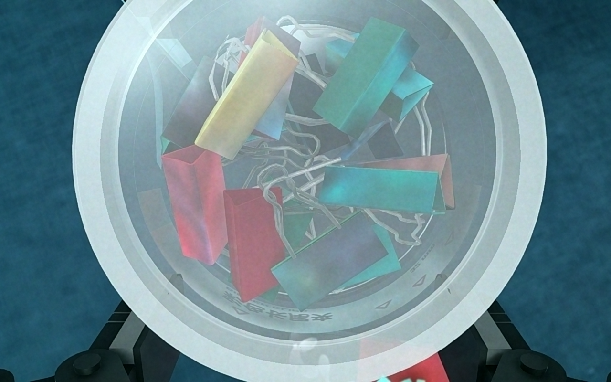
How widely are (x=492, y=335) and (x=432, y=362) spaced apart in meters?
0.10

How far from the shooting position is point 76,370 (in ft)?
0.32

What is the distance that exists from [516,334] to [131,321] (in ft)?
0.29

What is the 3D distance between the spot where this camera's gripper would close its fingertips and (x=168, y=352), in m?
0.04

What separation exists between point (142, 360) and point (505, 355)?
7.6 centimetres

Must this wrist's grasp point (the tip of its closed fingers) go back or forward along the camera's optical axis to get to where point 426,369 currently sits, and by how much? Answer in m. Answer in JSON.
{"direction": "forward", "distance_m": 0.053}

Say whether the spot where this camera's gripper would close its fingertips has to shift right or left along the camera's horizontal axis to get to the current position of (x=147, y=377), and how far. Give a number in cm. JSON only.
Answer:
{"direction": "left", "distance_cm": 3.6}

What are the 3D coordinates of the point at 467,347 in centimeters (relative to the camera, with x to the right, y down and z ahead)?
(3.7, 3.6, 11.5)

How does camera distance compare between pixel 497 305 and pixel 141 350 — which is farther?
pixel 497 305

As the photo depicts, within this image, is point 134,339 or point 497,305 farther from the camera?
point 497,305

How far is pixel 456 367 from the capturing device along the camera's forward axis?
0.12 m

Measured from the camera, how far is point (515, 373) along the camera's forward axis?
98mm

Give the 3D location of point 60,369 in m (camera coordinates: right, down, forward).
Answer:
(-0.048, 0.035, 0.099)

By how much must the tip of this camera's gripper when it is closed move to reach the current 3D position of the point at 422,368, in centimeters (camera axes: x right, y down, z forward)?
(4.6, 3.9, 5.3)

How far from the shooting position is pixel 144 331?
11.3 centimetres

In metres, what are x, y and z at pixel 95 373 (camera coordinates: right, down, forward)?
(-0.041, 0.035, 0.098)

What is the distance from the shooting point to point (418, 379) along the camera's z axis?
0.20 m

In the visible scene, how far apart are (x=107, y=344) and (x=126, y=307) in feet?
0.05

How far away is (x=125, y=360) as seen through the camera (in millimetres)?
108

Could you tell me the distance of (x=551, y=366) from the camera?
0.327ft

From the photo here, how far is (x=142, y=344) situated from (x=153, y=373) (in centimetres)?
1.2

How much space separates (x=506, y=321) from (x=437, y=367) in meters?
0.09

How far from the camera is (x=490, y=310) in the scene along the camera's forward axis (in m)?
0.13

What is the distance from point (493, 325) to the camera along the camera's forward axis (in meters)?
0.12
